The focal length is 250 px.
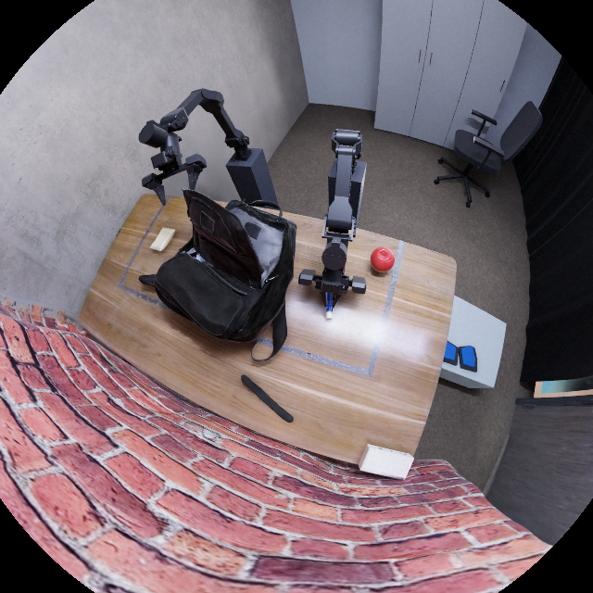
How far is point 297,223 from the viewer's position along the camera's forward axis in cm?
86.0

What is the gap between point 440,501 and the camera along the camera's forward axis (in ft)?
1.13

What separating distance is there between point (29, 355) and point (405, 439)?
99.1cm

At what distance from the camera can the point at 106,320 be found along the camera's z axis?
0.84 metres

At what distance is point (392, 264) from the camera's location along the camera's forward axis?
0.71 m

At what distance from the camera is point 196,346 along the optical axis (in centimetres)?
75.3

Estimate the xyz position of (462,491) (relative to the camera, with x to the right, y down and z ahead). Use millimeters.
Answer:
(402, 471, 366)

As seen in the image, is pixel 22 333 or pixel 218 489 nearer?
pixel 218 489

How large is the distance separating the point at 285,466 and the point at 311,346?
34.8 cm

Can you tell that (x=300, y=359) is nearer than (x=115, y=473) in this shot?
No

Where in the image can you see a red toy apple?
(381,264)

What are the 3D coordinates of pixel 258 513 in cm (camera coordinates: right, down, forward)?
(-6.0, 34.2, 27.9)

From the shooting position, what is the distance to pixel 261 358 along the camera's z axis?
0.72 m

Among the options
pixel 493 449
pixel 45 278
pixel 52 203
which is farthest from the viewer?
pixel 493 449

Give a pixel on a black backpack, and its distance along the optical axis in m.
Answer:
[245, 282], 0.645 m

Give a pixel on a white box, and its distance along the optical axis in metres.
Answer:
(379,458), 0.538 metres

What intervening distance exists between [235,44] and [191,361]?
2.09 meters

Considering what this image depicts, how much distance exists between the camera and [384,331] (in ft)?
2.29

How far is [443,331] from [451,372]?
0.69 meters

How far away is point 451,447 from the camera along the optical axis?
1.21 m
